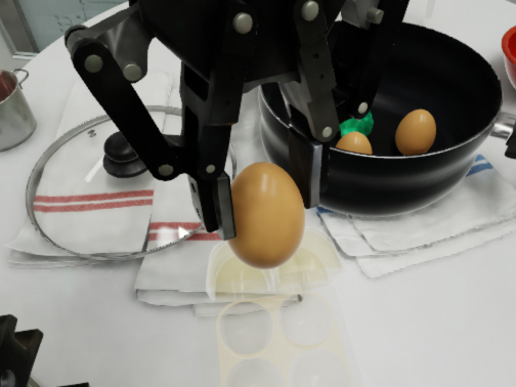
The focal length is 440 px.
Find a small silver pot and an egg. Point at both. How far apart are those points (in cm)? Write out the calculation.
Small silver pot: pixel (10, 120), depth ≈ 55.4 cm
Egg: pixel (271, 230), depth ≈ 20.3 cm
Gap in the image plane ≈ 32.8 cm
Depth gap = 55.4 − 20.3 = 35.1 cm
Distance = √(gap in the image plane² + depth gap²) = √(32.8² + 35.1²) = 48.0 cm
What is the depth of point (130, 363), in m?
0.383
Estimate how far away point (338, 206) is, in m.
0.441
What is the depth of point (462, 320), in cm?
39.0
